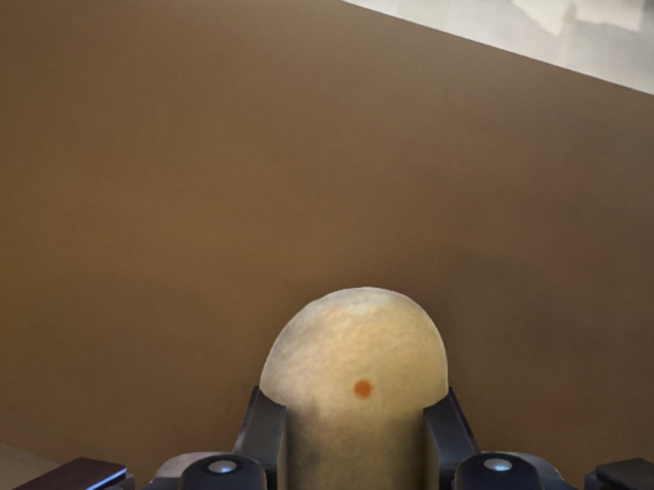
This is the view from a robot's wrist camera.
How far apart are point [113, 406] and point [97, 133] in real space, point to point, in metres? 0.075
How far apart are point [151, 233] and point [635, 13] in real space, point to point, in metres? 1.132
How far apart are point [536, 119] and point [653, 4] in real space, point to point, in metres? 1.089
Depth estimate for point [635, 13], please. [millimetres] 1147
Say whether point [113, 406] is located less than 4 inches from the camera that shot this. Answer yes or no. no
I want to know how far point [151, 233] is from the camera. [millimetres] 205
